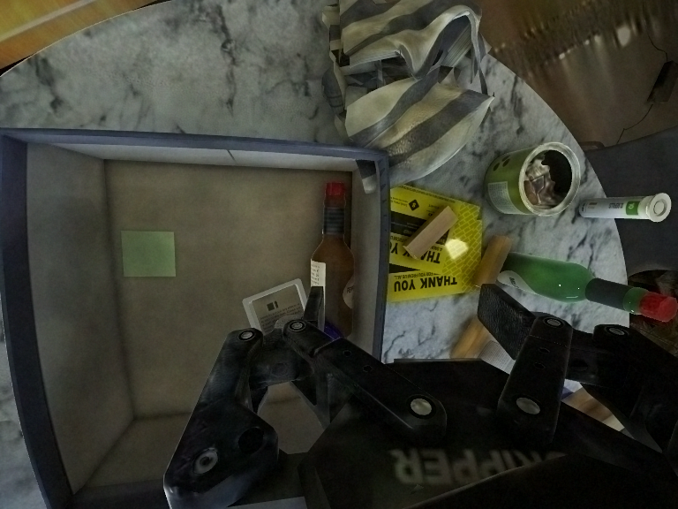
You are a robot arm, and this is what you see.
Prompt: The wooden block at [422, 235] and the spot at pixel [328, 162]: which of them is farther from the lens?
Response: The wooden block at [422, 235].

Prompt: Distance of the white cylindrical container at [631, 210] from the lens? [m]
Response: ~0.363 meters.

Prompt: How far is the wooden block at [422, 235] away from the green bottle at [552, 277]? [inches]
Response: ~6.0 inches.

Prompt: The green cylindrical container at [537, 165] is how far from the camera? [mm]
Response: ~349 millimeters.

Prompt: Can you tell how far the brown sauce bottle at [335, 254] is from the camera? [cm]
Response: ~31.1 centimeters.

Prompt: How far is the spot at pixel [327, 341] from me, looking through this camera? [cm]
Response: ~10.1 centimeters.

